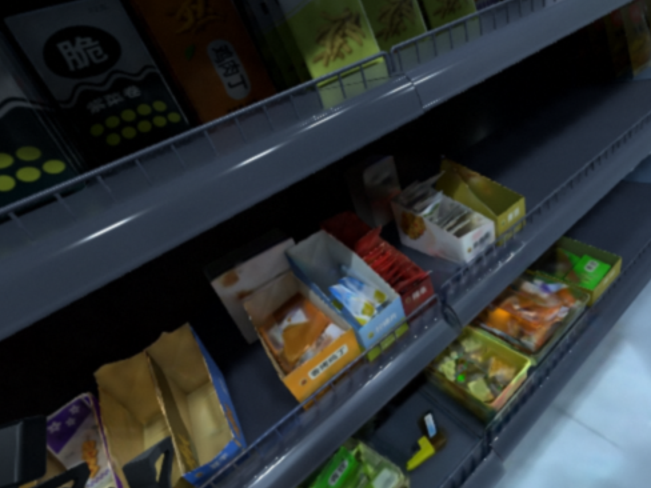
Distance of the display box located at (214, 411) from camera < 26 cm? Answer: No
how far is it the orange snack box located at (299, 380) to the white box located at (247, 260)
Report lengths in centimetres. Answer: About 22.4 cm.
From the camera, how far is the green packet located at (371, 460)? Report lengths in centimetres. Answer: It's roughly 69.6 cm from the lens.
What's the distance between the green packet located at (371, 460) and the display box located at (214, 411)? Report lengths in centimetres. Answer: It's about 36.9 cm.
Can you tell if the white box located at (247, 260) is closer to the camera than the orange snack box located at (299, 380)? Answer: No
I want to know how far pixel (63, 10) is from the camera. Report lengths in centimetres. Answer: 48.2 cm, roughly.
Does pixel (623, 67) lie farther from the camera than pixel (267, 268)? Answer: Yes
